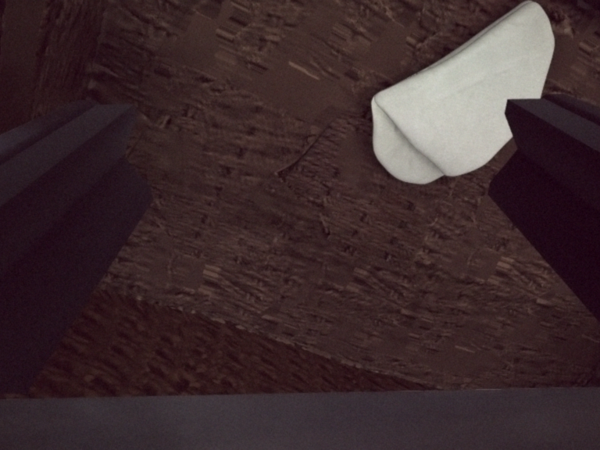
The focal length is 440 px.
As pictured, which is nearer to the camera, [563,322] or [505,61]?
[505,61]

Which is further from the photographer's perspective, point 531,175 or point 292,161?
point 292,161

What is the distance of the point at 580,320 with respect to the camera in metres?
0.303

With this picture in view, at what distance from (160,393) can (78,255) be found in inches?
6.10

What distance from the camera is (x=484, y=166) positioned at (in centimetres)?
24.8

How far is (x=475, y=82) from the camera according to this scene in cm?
21.5

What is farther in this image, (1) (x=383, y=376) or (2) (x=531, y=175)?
(1) (x=383, y=376)

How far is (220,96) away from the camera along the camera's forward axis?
0.719ft

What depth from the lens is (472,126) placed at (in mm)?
223

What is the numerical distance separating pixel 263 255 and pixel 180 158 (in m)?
0.072

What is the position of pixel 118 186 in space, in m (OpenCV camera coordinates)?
(-0.036, -0.008, 0.088)

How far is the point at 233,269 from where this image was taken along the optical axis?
0.852ft

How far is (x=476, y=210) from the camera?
0.854ft

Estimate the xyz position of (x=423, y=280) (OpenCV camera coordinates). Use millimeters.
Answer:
(77, 35, 277)

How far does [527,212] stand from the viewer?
8.4 centimetres

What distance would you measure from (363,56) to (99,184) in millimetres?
169

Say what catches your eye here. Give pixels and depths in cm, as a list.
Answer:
- cream sock [455, 133]: 22.1 cm

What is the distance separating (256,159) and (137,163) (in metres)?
0.061
